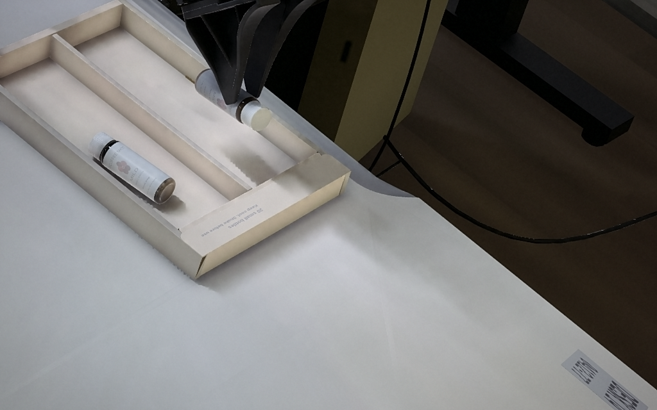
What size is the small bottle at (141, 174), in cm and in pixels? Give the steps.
Actual size ≈ 6.6 cm
Opposite edges: (104, 148), (171, 195)
Size in the image = √((171 − 104)² + (195 − 148)²) = 82 px
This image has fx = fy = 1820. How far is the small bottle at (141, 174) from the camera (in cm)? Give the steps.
Depth = focal length × actual size / size in the image = 1820 × 6.6 / 82 = 146.5 cm
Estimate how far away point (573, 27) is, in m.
3.152
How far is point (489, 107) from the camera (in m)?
2.921
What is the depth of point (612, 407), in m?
1.428
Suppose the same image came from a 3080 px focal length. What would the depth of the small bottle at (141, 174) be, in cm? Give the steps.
Depth = focal length × actual size / size in the image = 3080 × 6.6 / 82 = 247.9 cm
